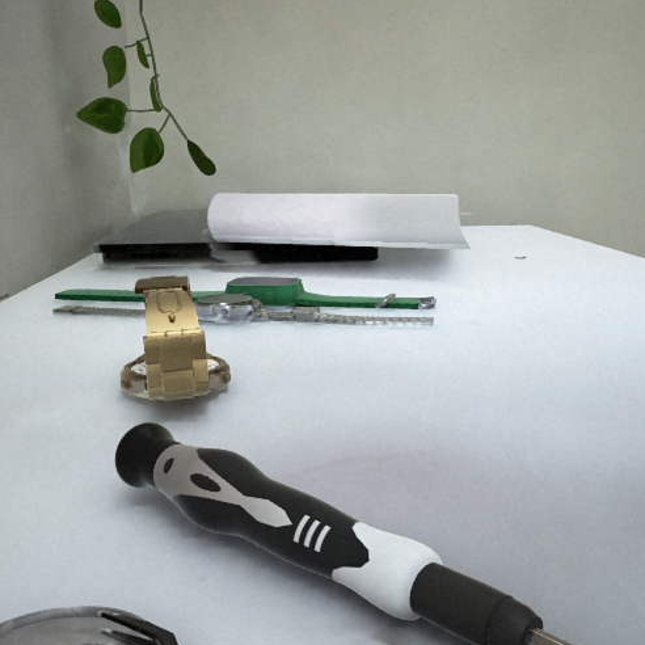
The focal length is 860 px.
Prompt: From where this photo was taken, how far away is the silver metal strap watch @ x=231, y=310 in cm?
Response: 48.2cm

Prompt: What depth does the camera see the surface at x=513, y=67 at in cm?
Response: 112.7cm

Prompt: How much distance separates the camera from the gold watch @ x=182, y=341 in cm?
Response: 29.1cm

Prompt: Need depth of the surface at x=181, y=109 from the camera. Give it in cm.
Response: 113.0cm

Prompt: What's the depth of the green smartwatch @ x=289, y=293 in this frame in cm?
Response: 53.1cm

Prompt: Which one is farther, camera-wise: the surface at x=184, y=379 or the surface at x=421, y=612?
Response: the surface at x=184, y=379

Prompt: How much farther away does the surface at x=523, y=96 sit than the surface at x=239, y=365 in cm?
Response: 74.7cm

